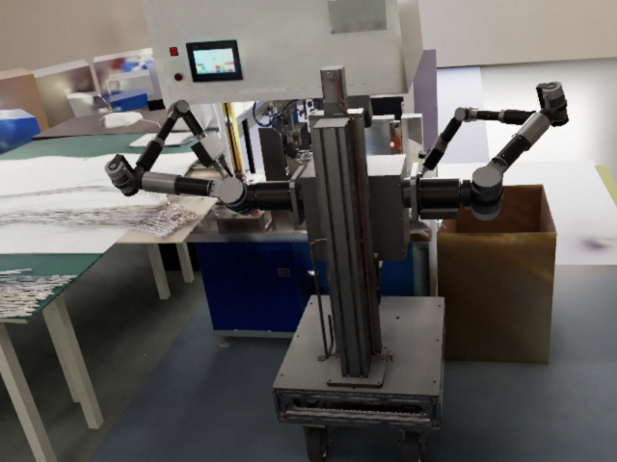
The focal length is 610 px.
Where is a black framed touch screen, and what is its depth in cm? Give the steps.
Position in the image: (225, 65)
Opposite edges: (188, 63), (239, 59)
Size in pixels = √((239 - 188)² + (63 - 59)²) = 51 px
Actual size ≈ 19.8 cm
Depth = focal length × actual size / size in pixels = 610 × 19.8 / 51 = 236.8 cm
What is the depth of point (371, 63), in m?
2.137
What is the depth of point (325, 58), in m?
2.159
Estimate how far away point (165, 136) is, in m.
2.142
